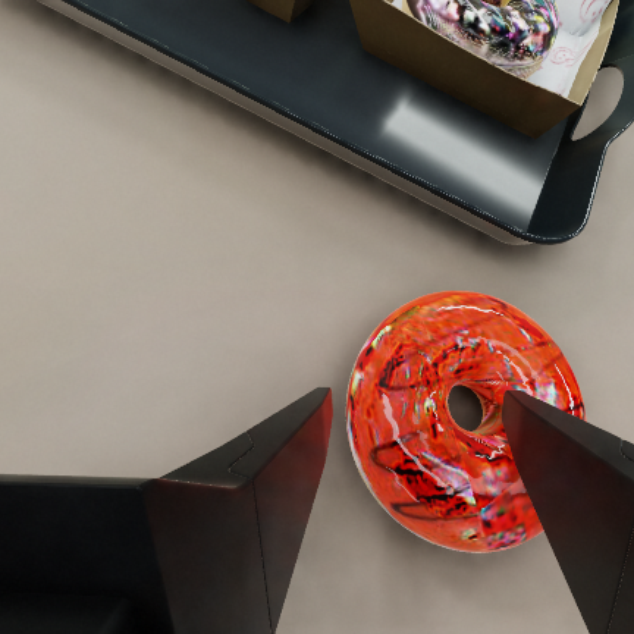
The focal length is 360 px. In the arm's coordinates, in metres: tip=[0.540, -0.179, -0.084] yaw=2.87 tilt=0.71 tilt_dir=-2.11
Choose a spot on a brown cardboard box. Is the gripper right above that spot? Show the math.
Brown cardboard box: pixel (514, 106)
Spot straight below the gripper: (406, 409)
Error right in the image ≈ 0.070 m
Error up in the image ≈ 0.175 m
Image right, in the arm's axes = (cos(yaw), sin(yaw)) = (cos(2.87), sin(2.87)) = (-0.963, 0.268)
Image up, in the arm's axes = (-sin(yaw), cos(yaw)) = (-0.268, -0.963)
Move = error right · image right + error up · image up = 0.070 · (-0.963, 0.268) + 0.175 · (-0.268, -0.963) = (-0.114, -0.150) m
Goal = tip + move = (0.540, -0.179) + (-0.114, -0.150) = (0.426, -0.329) m
Distance to move = √((-0.114)² + (-0.150)²) = 0.188 m
Lined up (within 0.02 m)? 0.188 ≥ 0.02, so no
